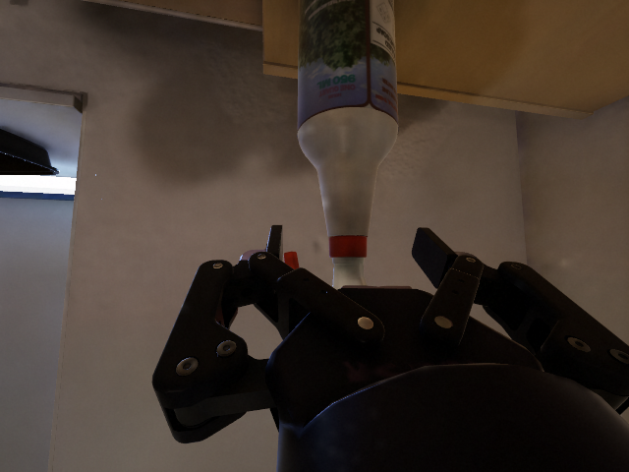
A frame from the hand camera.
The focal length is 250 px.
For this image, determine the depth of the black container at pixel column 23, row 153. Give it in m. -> 0.414 metres
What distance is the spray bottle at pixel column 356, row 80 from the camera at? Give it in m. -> 0.177 metres
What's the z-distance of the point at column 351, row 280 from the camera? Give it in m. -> 0.195 metres
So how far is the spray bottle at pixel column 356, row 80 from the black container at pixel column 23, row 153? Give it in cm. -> 56.8 centimetres
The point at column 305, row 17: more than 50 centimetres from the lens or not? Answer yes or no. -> no
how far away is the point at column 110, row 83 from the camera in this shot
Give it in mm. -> 366 millimetres
